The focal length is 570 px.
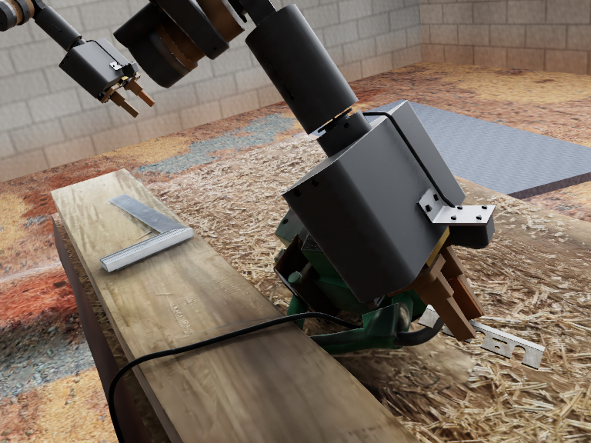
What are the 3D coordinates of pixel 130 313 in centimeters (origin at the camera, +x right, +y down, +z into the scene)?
(-21.6, 12.0, 73.0)

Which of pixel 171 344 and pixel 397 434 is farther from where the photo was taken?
pixel 171 344

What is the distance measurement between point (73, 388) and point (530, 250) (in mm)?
1755

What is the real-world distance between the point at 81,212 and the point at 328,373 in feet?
2.333

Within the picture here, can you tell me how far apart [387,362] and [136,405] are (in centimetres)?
30.3

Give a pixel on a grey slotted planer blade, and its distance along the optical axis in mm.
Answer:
(531,354), 401 mm

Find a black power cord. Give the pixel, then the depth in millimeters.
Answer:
[145,359], 619 millimeters

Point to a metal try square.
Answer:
(124, 256)

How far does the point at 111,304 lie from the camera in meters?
0.756

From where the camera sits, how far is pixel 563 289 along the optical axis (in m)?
0.762

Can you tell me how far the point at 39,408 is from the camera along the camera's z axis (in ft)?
6.443

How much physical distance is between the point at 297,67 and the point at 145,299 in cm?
48.3

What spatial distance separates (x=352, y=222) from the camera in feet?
1.111

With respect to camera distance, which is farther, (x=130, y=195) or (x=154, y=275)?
(x=130, y=195)

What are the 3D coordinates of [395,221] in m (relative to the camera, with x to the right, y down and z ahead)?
(0.061, 0.000, 0.354)

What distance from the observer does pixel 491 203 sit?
1.019m

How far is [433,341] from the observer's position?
70.3 cm

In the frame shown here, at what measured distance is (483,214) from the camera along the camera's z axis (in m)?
0.373

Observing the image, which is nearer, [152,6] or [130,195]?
[152,6]

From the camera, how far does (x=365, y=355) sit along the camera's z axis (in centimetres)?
69.3
